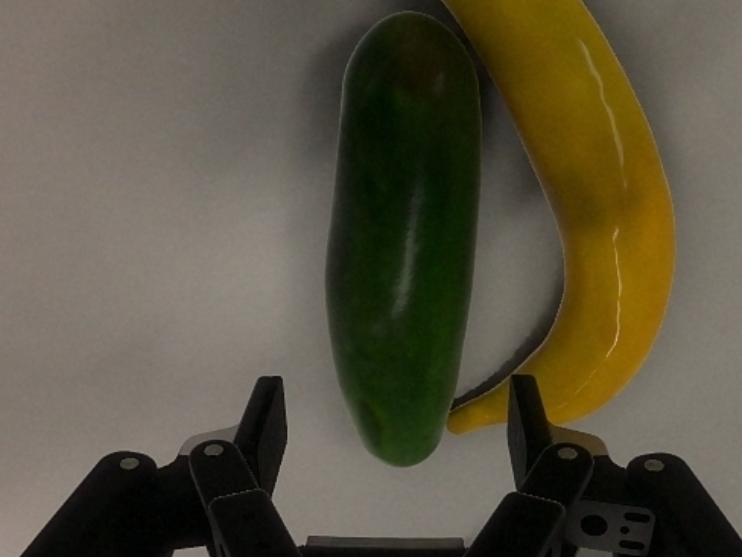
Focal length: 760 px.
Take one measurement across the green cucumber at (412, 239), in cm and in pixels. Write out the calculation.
Real span ≈ 4.6 cm
Endpoints: (328, 231), (475, 246)
Span in the image = √((475 - 328)² + (246 - 231)²) = 148 px
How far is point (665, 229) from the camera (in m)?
0.228
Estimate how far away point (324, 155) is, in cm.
25.1
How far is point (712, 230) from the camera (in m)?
0.262
